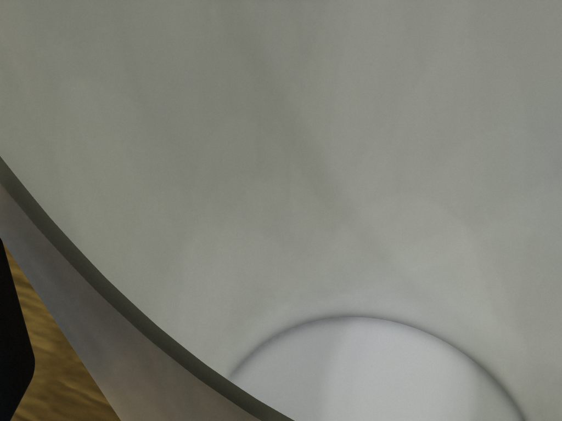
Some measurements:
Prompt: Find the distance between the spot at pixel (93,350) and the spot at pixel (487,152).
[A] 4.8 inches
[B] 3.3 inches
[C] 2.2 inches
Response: [B] 3.3 inches

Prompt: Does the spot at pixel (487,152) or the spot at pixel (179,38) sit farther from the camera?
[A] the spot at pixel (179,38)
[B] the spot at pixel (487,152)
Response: [B] the spot at pixel (487,152)

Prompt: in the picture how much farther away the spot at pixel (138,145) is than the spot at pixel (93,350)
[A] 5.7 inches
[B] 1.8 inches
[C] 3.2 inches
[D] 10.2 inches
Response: [B] 1.8 inches

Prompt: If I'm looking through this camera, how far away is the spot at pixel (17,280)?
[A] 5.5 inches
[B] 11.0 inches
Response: [A] 5.5 inches

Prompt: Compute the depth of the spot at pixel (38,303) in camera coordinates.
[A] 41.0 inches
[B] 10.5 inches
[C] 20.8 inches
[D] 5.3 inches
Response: [D] 5.3 inches

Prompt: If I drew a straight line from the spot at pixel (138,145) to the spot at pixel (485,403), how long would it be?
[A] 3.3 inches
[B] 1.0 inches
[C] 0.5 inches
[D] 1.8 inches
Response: [A] 3.3 inches

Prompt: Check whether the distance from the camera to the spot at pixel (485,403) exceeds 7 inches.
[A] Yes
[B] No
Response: [B] No

